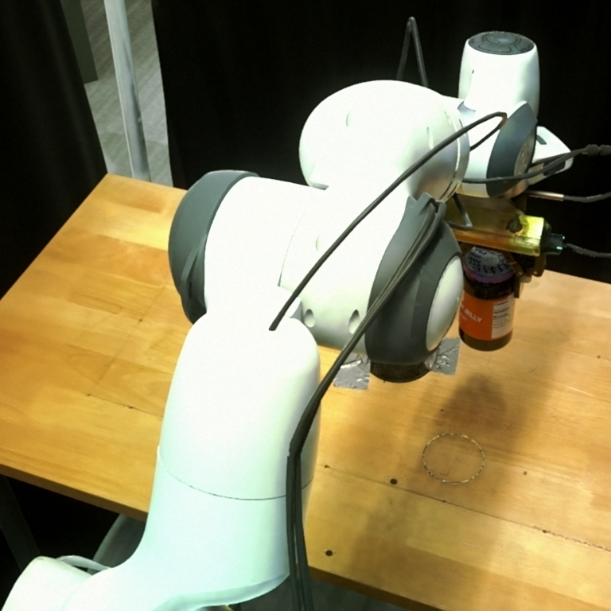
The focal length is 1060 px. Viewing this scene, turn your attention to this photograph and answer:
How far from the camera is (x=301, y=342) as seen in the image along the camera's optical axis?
0.688m

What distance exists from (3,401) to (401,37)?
32.96 inches

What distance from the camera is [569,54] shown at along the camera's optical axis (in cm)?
166.1

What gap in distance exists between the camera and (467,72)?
110.6 centimetres

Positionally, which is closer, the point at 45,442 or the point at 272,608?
the point at 45,442

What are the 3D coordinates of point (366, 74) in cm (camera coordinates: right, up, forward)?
(10.3, 39.3, 180.3)

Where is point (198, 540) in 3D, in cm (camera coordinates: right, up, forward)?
(-7.1, -15.5, 70.0)

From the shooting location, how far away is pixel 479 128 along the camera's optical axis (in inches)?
41.34

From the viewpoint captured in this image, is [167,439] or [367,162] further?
[367,162]

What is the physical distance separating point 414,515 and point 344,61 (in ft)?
2.724

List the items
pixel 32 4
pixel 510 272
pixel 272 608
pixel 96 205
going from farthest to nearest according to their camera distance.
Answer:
pixel 272 608 > pixel 96 205 > pixel 32 4 > pixel 510 272

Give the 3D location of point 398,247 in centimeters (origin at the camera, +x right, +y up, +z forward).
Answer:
(6.1, 3.9, 70.0)

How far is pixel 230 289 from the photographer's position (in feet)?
2.383

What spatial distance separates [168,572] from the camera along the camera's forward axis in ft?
2.362

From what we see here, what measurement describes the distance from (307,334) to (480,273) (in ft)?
2.059

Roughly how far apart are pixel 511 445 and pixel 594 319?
0.265 m

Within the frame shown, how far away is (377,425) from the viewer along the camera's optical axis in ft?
4.679

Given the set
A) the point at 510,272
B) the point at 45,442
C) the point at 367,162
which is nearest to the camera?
the point at 367,162

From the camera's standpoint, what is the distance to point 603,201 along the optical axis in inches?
71.39

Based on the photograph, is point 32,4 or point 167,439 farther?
point 32,4

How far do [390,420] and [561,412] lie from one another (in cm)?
22.9

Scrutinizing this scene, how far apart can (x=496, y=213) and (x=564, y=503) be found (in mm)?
398

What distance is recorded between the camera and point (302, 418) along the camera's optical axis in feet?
2.208
